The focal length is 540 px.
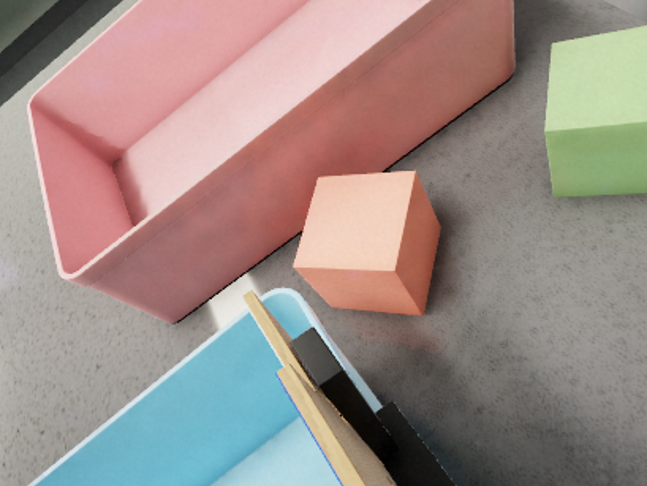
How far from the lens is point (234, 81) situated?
52.4 centimetres

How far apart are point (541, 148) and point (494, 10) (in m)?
0.09

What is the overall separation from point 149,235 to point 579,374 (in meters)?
0.25

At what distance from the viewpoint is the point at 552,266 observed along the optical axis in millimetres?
321

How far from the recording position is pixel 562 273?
317mm

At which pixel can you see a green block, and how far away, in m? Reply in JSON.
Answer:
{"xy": [627, 133], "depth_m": 0.286}

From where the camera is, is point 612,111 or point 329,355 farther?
point 612,111

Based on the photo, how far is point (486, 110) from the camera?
15.52 inches

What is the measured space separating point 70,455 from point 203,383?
0.245 ft

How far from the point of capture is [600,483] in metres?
0.26

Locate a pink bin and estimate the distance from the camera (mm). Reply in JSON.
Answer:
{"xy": [287, 3], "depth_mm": 528}

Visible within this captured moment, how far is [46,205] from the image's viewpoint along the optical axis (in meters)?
0.37

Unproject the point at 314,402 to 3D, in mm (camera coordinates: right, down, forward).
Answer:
(-3, 33, 110)

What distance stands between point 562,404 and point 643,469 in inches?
1.58

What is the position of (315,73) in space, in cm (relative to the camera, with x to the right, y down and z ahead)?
(-1.1, -14.4, 48.0)

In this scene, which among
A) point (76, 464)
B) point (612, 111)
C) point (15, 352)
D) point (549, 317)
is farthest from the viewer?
point (15, 352)

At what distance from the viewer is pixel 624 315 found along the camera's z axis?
29.5 cm

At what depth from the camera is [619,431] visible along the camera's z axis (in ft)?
0.89

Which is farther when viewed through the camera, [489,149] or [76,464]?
[489,149]

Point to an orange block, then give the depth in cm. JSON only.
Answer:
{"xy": [348, 239], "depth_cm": 30.8}
